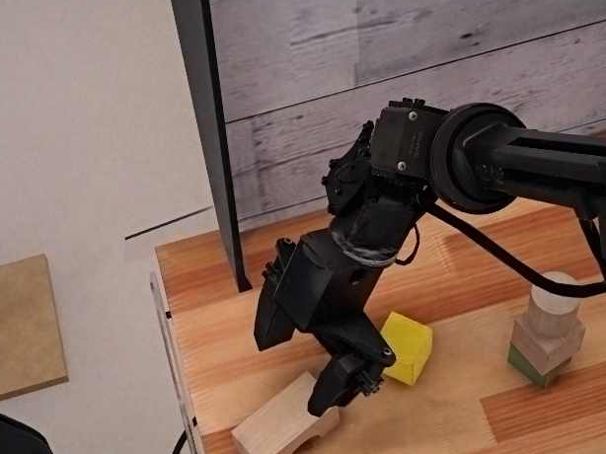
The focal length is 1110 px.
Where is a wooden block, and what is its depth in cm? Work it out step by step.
Location: (258, 432)
Endpoints: (266, 402), (300, 445)
Apparent span = √((300 − 266)² + (445 − 402)²) = 55 px
Physical span ≈ 3.2 cm
Depth = focal length × physical span / apparent span = 1110 × 3.2 / 55 = 64.6 cm
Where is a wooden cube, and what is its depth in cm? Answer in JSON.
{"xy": [542, 356], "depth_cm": 64.8}
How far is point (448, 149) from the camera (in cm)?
47.1
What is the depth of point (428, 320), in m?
0.725
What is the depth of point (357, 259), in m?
0.573
